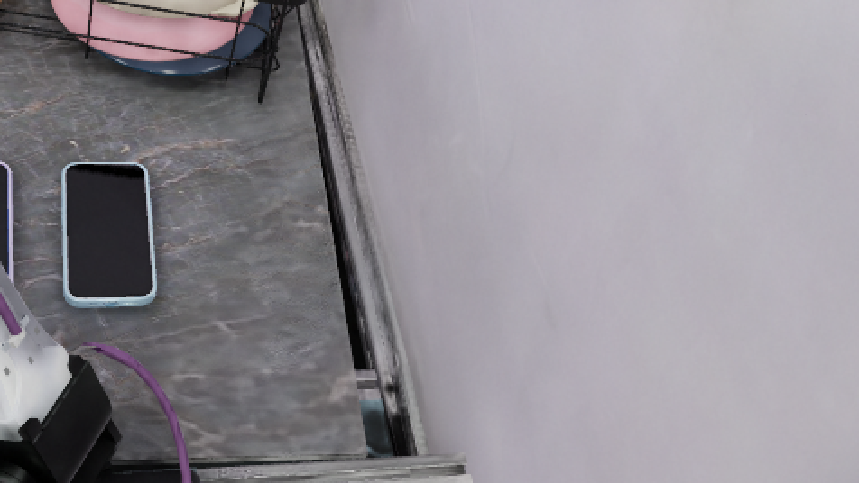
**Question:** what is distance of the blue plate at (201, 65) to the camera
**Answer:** 1209 mm

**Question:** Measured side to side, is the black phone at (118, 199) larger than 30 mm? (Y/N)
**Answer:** Y

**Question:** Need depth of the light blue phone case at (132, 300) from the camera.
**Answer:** 1039 mm

